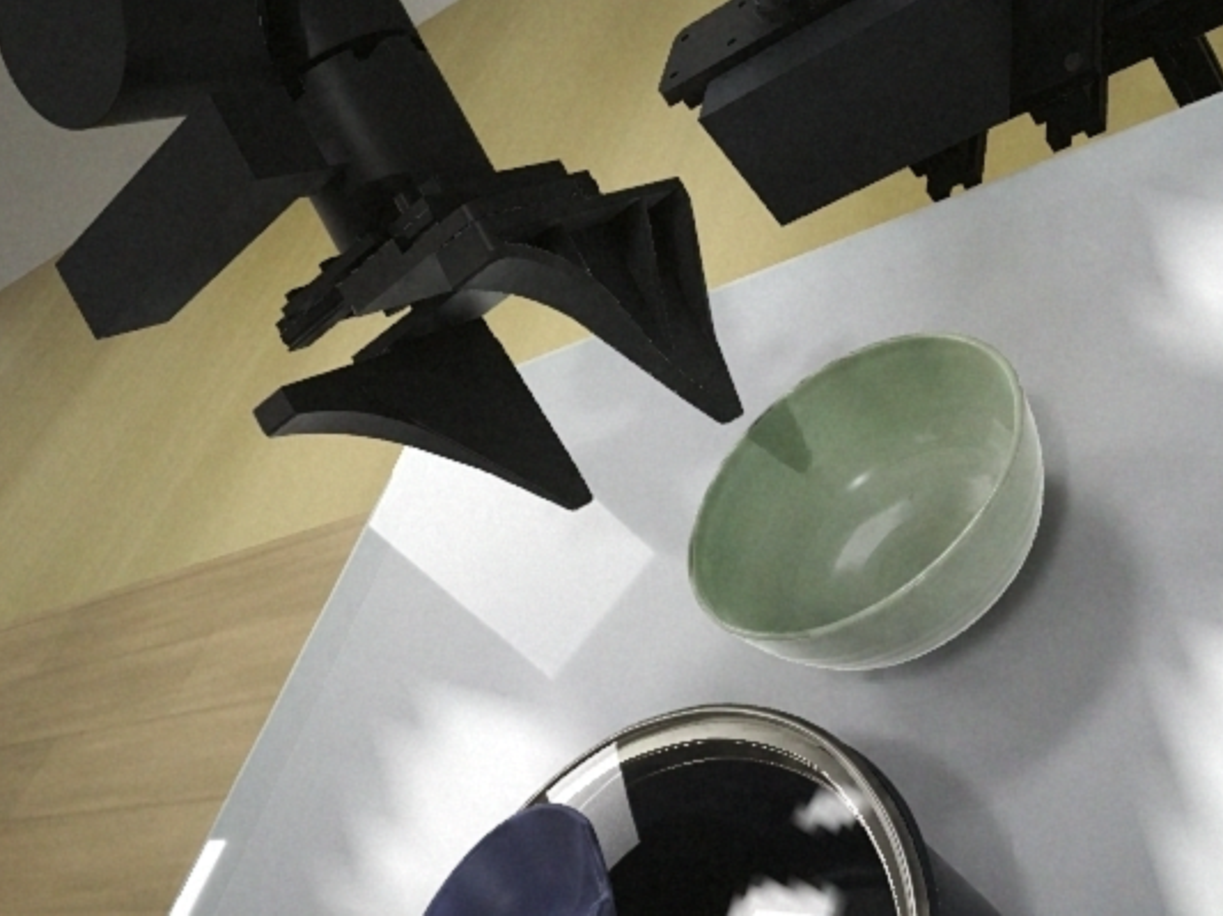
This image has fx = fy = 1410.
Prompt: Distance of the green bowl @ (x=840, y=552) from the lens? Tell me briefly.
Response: 52.9 centimeters from the camera.

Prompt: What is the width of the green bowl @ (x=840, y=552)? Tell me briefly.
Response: Just about 12.8 centimeters.

